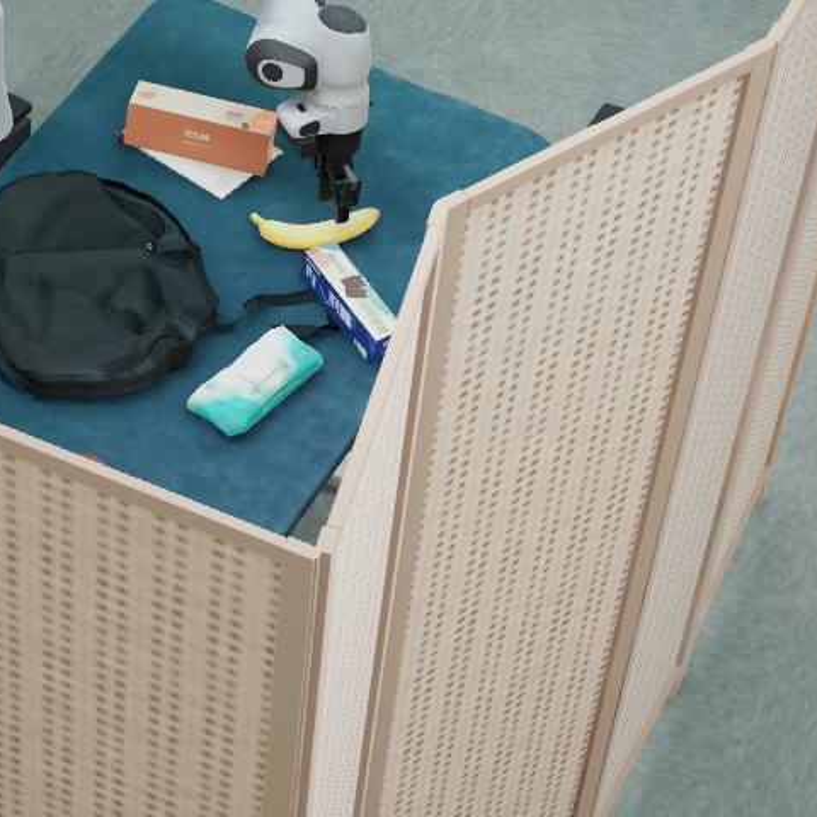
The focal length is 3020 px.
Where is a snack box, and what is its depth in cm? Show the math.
Pixel: (348, 297)
Endpoints: (330, 315), (369, 285)
Apparent span = sqrt((369 - 330)**2 + (315 - 285)**2) = 49 px
Actual span ~ 7.4 cm
Depth = focal length * actual span / apparent span = 3020 * 7.4 / 49 = 456.1 cm
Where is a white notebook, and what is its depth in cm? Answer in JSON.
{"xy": [215, 179], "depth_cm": 464.4}
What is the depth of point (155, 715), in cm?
313.3
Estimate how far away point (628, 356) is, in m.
3.694
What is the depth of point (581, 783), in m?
4.431
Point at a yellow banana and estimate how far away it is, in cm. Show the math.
Pixel: (317, 237)
Endpoints: (260, 231), (369, 226)
Apparent span = sqrt((369 - 260)**2 + (231 - 226)**2) = 109 px
Actual span ~ 16.6 cm
Depth = focal length * actual span / apparent span = 3020 * 16.6 / 109 = 459.9 cm
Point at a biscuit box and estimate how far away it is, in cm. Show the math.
Pixel: (249, 152)
Endpoints: (127, 110), (272, 145)
Apparent span = sqrt((272 - 127)**2 + (145 - 110)**2) = 149 px
Actual span ~ 23.0 cm
Depth = focal length * actual span / apparent span = 3020 * 23.0 / 149 = 466.2 cm
